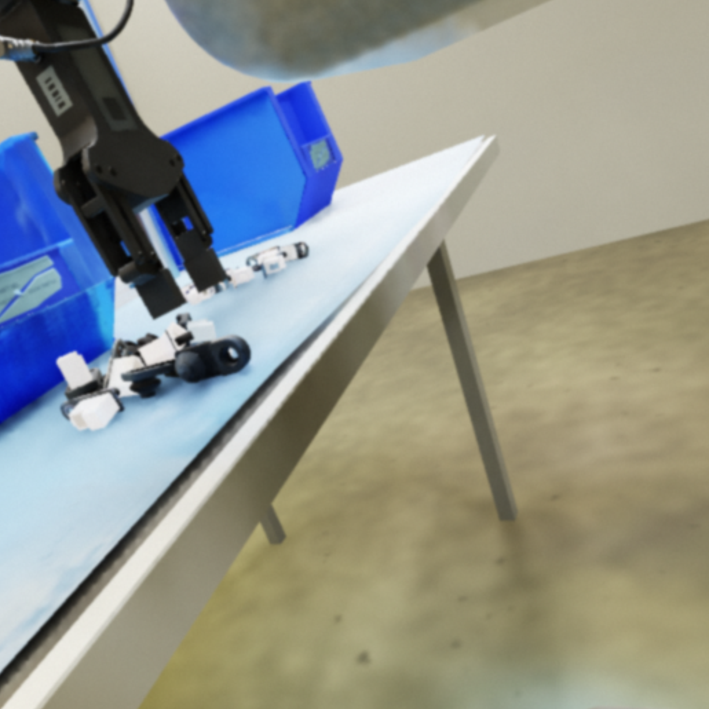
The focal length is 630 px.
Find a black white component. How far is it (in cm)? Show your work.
Location: (209, 365)
Opposite edges: (176, 370), (250, 348)
Apparent size = sqrt((250 - 176)**2 + (370 - 348)**2) = 77 px
Physical size ~ 4.3 cm
Depth = focal length * physical size / apparent size = 630 * 4.3 / 77 = 35.2 cm
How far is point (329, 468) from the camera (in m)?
2.07
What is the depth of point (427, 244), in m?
0.56
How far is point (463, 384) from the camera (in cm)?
135.8
